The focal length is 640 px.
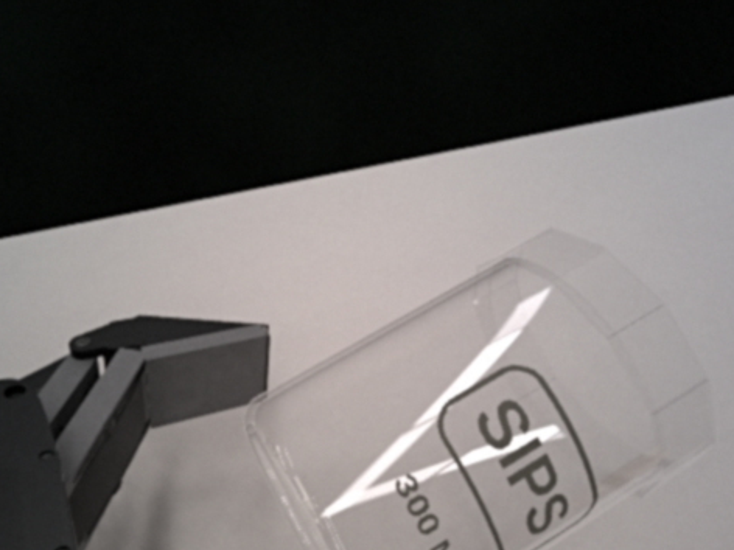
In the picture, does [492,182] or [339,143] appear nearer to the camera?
[492,182]

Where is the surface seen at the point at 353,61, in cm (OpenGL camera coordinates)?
(-2.8, 41.3, -126.2)

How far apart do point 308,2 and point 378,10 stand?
12.8 cm

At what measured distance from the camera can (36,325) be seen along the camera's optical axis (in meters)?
0.309

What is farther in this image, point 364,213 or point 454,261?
point 364,213

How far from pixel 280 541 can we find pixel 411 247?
146mm

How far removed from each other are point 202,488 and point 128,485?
1.20 inches

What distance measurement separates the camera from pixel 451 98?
50.98 inches

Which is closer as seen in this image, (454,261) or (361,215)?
(454,261)

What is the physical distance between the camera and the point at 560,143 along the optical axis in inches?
13.26

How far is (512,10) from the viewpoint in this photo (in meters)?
1.194

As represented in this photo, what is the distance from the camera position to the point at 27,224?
1.458 metres

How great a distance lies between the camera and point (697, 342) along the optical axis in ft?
0.753

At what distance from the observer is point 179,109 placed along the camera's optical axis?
1269 mm

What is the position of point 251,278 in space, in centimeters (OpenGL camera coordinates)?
(-5.6, -0.2, -30.4)

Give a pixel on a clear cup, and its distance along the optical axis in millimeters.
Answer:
(574, 406), 145 millimeters

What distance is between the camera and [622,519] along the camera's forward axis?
0.187 metres

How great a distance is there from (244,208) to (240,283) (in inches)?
2.47
